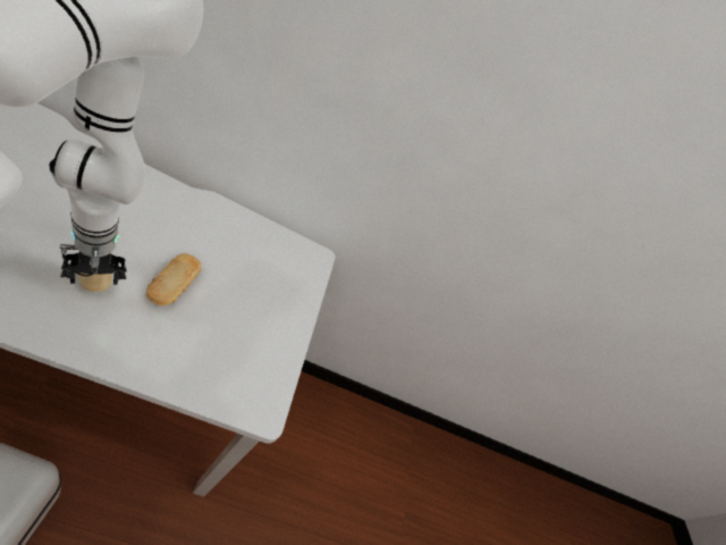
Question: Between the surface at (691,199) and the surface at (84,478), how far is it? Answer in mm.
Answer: 1845 mm

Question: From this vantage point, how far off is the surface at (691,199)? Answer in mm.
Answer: 972 mm

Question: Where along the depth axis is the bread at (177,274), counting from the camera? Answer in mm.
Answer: 917 mm

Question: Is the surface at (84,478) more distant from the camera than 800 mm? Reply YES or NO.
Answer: YES

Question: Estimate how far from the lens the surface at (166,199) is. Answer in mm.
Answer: 1067 mm

